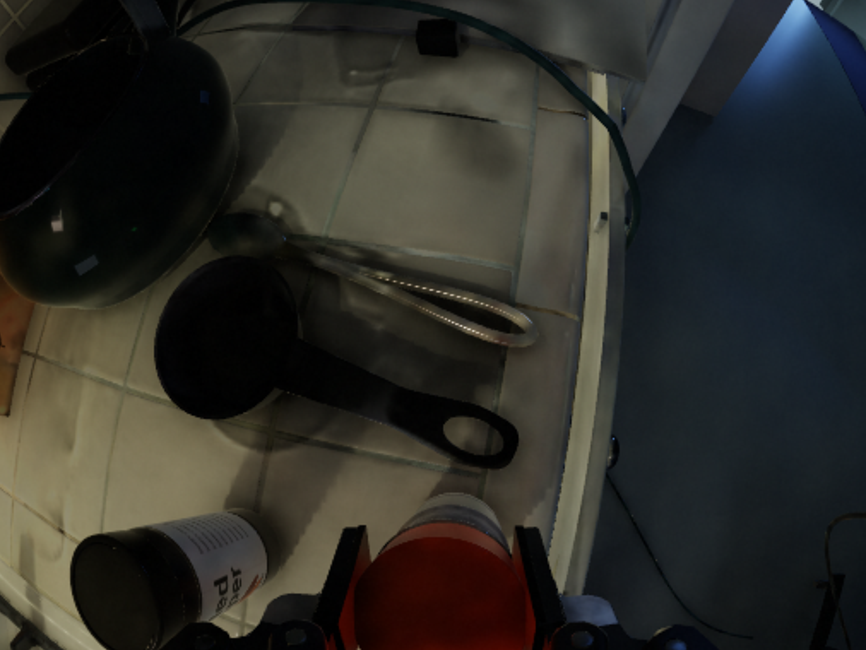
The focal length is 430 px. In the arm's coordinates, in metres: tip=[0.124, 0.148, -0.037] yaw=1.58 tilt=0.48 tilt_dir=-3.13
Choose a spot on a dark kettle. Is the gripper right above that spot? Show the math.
Dark kettle: pixel (77, 207)
Where the gripper would land: (443, 538)
Gap right in the image: about -0.181 m
Gap up in the image: about 0.134 m
Image right, in the arm's axes = (cos(yaw), sin(yaw)) = (cos(1.58), sin(1.58)) = (-0.009, 1.000)
Image up, in the arm's axes = (-sin(yaw), cos(yaw)) = (-1.000, -0.009)
Move = gap right * image right + gap up * image up = -0.181 * (-0.009, 1.000) + 0.134 * (-1.000, -0.009) = (-0.132, -0.182) m
New position = tip + move = (0.124, 0.148) + (-0.132, -0.182) = (-0.008, -0.034) m
Length of the move = sqrt((-0.132)^2 + (-0.182)^2) = 0.225 m
Lined up (within 0.02 m)? 0.225 >= 0.02, so no
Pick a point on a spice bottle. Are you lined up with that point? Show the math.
Spice bottle: pixel (223, 572)
Where the gripper would land: (443, 538)
Gap right in the image: about -0.084 m
Gap up in the image: about -0.021 m
Image right, in the arm's axes = (cos(yaw), sin(yaw)) = (cos(1.58), sin(1.58)) = (-0.009, 1.000)
Image up, in the arm's axes = (-sin(yaw), cos(yaw)) = (-1.000, -0.009)
Move = gap right * image right + gap up * image up = -0.084 * (-0.009, 1.000) + (-0.021) * (-1.000, -0.009) = (0.022, -0.084) m
New position = tip + move = (0.124, 0.148) + (0.022, -0.084) = (0.146, 0.064) m
Length of the move = sqrt(0.022^2 + (-0.084)^2) = 0.087 m
Lined up (within 0.02 m)? 0.087 >= 0.02, so no
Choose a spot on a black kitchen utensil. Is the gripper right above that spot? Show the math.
Black kitchen utensil: pixel (225, 317)
Where the gripper would land: (443, 538)
Gap right in the image: about -0.126 m
Gap up in the image: about 0.100 m
Image right, in the arm's axes = (cos(yaw), sin(yaw)) = (cos(1.58), sin(1.58)) = (-0.009, 1.000)
Image up, in the arm's axes = (-sin(yaw), cos(yaw)) = (-1.000, -0.009)
Move = gap right * image right + gap up * image up = -0.126 * (-0.009, 1.000) + 0.100 * (-1.000, -0.009) = (-0.099, -0.127) m
New position = tip + move = (0.124, 0.148) + (-0.099, -0.127) = (0.025, 0.021) m
Length of the move = sqrt((-0.099)^2 + (-0.127)^2) = 0.161 m
Lined up (within 0.02 m)? 0.161 >= 0.02, so no
